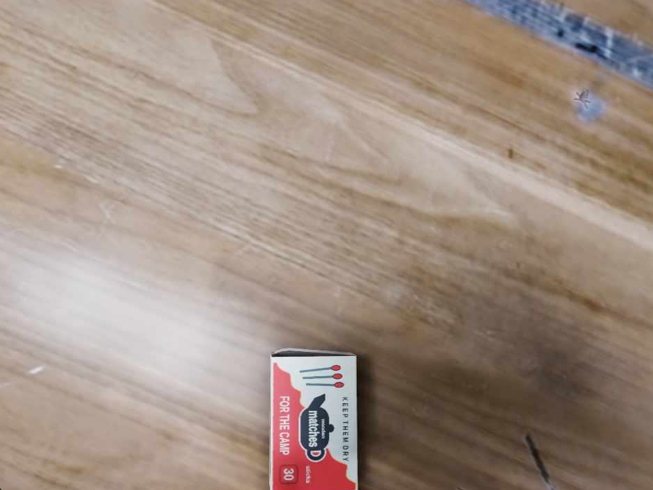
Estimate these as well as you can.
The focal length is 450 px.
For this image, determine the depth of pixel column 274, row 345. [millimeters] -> Pixel column 274, row 345 sits about 196 mm away.
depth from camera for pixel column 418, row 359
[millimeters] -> 199 mm or so.
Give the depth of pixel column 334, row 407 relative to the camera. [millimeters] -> That's 182 mm.
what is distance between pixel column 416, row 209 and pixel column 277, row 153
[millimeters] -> The distance is about 69 mm.
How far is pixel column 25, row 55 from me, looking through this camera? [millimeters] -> 204 mm or so.
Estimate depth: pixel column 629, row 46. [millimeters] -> Estimated at 221 mm.
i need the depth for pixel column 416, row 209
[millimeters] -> 207 mm, roughly.
